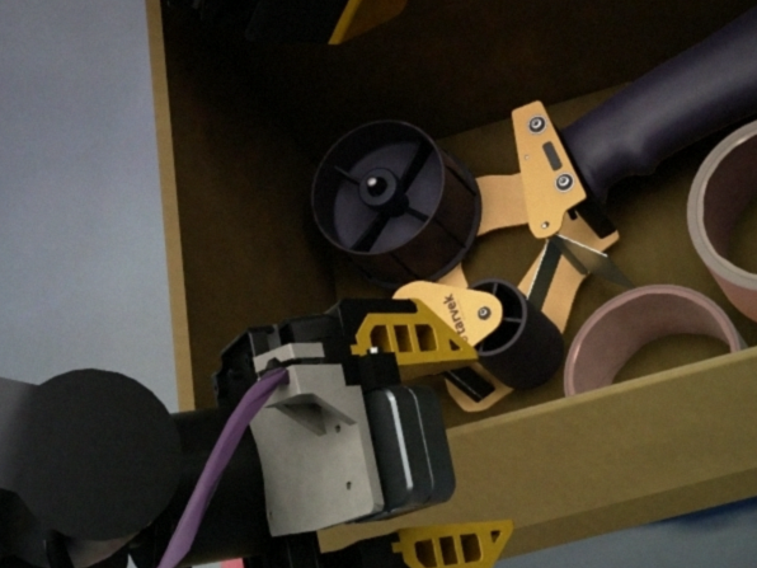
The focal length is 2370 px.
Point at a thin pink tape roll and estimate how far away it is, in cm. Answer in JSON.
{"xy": [605, 325], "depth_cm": 111.2}
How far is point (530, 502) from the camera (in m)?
1.042
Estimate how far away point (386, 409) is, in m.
0.802
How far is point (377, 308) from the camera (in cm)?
88.7
